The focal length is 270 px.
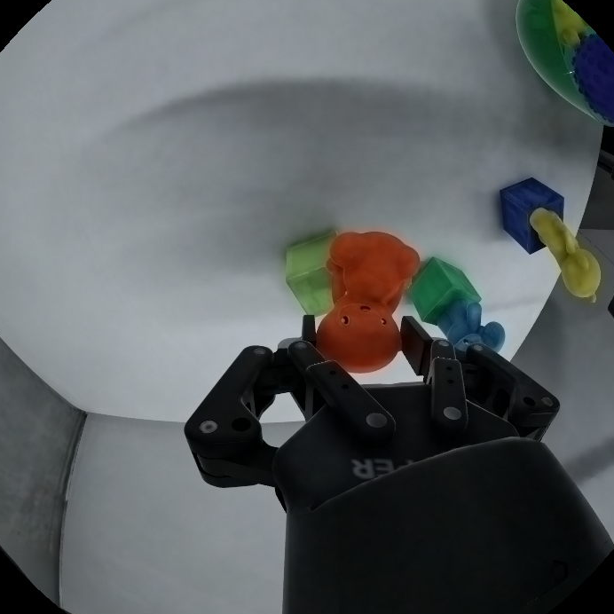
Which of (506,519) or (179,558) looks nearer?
(506,519)

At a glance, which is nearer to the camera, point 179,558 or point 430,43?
point 430,43

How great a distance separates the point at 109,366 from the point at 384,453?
1.804 feet

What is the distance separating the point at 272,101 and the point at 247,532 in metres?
0.670

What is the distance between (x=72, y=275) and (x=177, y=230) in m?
0.196

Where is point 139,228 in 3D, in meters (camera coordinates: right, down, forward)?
(-0.177, -0.082, 0.242)

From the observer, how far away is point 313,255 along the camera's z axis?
0.242m

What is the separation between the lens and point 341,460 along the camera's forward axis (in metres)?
0.065

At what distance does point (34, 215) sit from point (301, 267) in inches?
13.79

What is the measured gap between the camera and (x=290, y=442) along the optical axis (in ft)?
0.237

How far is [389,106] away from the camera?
0.174m

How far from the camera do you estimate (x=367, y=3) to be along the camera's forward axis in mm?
109

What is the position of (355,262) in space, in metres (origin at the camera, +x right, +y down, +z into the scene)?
(0.029, -0.027, 0.158)

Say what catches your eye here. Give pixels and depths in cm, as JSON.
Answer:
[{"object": "green cube", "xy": [430, 303], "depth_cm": 26.9}, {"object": "blue cube", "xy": [515, 200], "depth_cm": 19.8}, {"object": "yellow toy", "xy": [579, 263], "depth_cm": 14.4}, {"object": "orange toy", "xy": [381, 271], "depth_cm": 15.4}]

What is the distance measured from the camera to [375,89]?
0.537 feet

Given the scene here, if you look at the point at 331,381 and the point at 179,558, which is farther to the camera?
the point at 179,558

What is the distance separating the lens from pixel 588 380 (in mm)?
466

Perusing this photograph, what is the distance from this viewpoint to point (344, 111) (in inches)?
7.03
